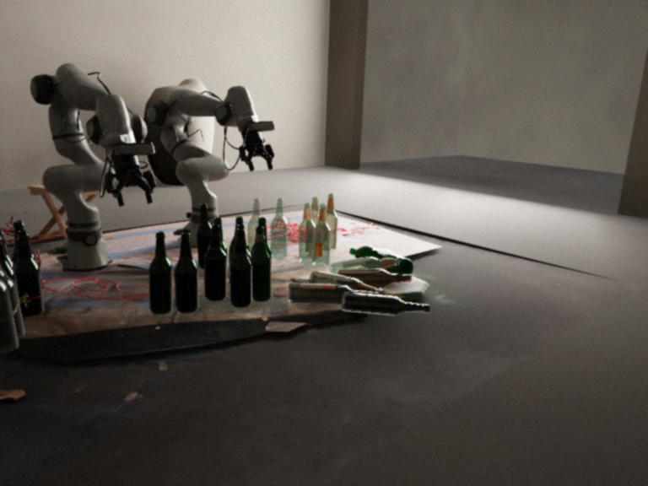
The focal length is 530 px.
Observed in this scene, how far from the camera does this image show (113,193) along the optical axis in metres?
1.603

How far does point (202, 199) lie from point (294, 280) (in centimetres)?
61.3

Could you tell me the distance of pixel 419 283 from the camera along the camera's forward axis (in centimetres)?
197.9

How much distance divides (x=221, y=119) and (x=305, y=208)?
49.1 cm

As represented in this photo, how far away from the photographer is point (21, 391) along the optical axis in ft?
3.984

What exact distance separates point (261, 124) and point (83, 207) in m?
0.727

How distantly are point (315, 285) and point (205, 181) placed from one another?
2.654ft

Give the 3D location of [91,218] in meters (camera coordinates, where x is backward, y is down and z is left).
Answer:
(-1.993, -0.090, 0.872)

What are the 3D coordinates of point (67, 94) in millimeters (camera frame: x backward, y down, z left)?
(-1788, -498, 864)

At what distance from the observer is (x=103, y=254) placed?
2.065 metres

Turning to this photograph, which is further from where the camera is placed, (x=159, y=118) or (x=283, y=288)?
(x=159, y=118)

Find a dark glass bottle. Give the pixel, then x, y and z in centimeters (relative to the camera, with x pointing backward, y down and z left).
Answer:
[372, 305], at (-169.5, 19.8, -15.5)

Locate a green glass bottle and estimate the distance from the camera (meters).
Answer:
[160, 263], 1.630 meters

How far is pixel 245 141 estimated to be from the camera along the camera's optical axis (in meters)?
2.102

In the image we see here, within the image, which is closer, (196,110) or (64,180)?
(64,180)

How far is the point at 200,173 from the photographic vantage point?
7.390 ft

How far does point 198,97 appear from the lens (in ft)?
7.449

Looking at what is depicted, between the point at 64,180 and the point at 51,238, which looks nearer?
the point at 64,180

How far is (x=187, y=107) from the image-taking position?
2.272 metres
